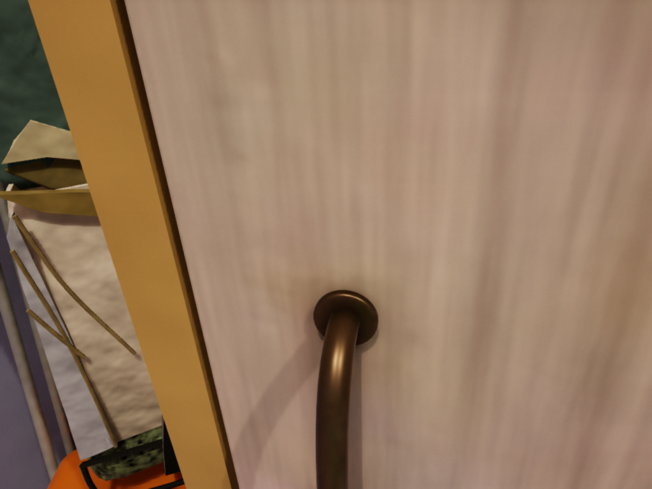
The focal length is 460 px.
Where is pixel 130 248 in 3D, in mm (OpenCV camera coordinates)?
(-56, 1, 131)

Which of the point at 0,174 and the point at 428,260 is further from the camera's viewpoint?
the point at 0,174

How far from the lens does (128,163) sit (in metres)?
0.117

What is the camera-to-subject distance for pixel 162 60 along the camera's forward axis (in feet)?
0.337

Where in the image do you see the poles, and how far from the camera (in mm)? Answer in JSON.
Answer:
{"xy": [7, 311], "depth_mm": 463}

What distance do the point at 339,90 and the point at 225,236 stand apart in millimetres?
49

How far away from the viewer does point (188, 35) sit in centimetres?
9.9

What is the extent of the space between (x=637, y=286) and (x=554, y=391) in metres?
0.037

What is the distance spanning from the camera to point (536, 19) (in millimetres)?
84

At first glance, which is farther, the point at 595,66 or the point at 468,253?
the point at 468,253

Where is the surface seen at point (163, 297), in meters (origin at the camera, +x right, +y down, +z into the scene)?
(-0.049, 0.016, 0.137)

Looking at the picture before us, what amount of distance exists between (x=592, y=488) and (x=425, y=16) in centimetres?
14.3

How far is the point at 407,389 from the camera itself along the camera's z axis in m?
0.135

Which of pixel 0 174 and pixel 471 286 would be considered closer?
pixel 471 286

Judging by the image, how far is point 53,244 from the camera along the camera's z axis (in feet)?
1.146

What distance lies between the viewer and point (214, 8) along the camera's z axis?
0.095 meters

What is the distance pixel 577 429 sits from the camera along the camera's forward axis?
0.129 meters

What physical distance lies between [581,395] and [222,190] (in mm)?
109
